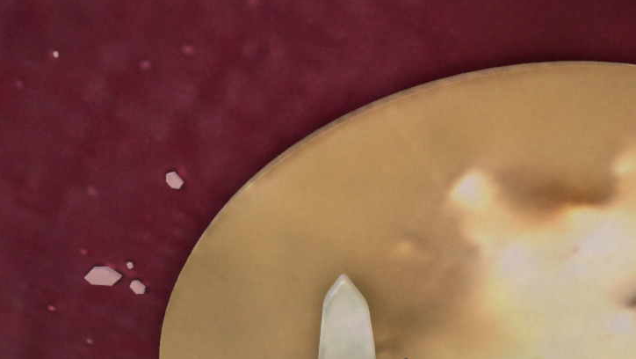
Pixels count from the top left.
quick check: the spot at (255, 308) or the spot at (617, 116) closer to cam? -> I'd say the spot at (617, 116).
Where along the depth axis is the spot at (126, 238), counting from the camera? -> Approximately 110 millimetres.
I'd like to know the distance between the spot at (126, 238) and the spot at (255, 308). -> It comes to 39 millimetres.
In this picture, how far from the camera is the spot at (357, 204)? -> That's 96 millimetres.
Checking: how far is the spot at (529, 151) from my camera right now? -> Looks like 89 millimetres.
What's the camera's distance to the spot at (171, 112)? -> The spot at (171, 112) sits about 94 millimetres away.
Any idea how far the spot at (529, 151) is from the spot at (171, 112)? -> Approximately 81 millimetres.
